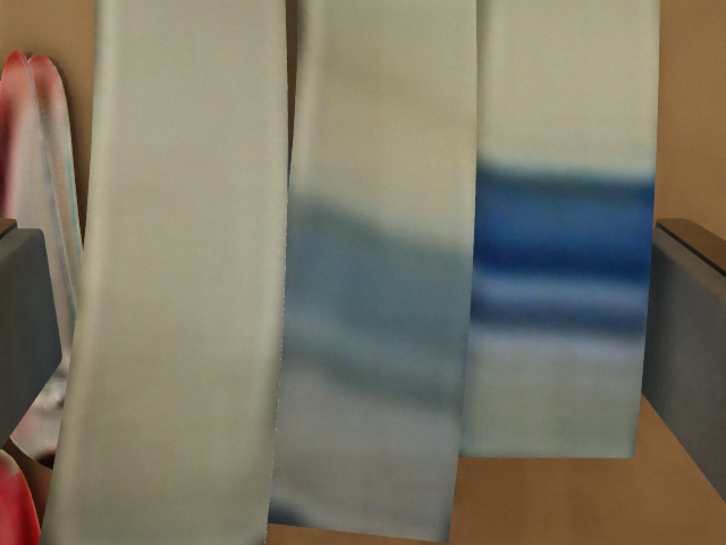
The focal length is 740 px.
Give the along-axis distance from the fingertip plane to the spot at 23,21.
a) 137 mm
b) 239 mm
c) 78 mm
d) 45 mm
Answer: c
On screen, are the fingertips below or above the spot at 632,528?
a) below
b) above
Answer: b
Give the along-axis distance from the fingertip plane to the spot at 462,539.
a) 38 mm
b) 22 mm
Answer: a
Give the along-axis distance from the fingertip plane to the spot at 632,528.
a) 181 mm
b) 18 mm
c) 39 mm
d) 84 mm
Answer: c
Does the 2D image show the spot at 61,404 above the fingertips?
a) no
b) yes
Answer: a
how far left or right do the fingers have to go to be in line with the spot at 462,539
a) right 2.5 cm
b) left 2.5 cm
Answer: a
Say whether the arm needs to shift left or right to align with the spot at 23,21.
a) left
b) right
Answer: a
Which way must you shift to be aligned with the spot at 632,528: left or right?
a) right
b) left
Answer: a
